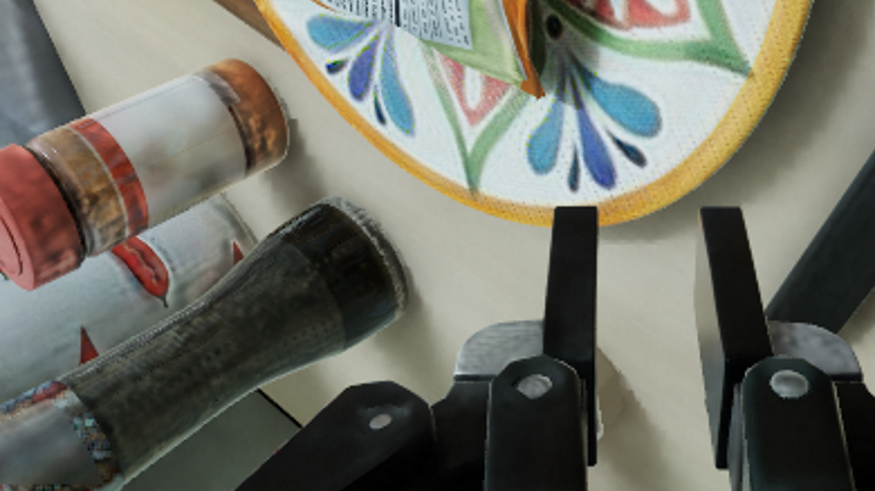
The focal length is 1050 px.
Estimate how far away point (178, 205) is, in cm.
43.2
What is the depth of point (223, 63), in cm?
45.9
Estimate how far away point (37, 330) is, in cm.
46.2
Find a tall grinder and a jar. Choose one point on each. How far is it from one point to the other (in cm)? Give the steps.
Tall grinder: pixel (234, 346), depth ≈ 40.3 cm
Jar: pixel (113, 173), depth ≈ 40.7 cm
Offset across the image ≈ 8.2 cm
Depth offset = 40.7 - 40.3 = 0.4 cm
Distance = √(offset across the image² + depth offset²) = √(8.2² + 0.4²) = 8.2 cm
